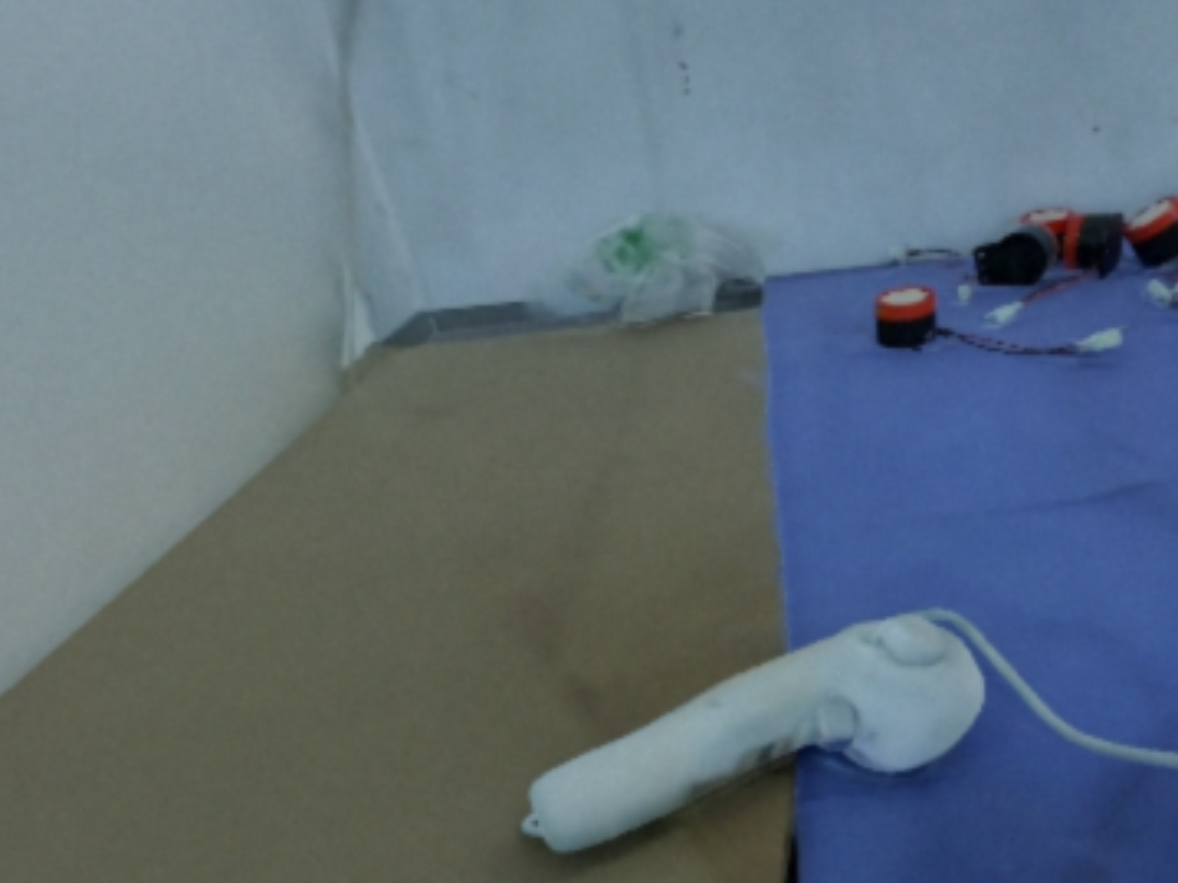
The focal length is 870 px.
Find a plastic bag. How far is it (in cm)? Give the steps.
Pixel: (657, 287)
Edge pixels: (564, 281), (741, 246)
Size in pixels = sqrt((741 - 564)**2 + (281 - 246)**2) = 180 px
True size ~ 18.8 cm
Depth = focal length * true size / size in pixels = 870 * 18.8 / 180 = 90.9 cm
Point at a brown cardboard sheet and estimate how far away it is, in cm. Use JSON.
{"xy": [234, 812], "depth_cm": 40.0}
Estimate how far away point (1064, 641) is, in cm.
41.2
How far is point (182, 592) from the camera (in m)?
0.59
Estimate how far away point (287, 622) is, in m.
0.54
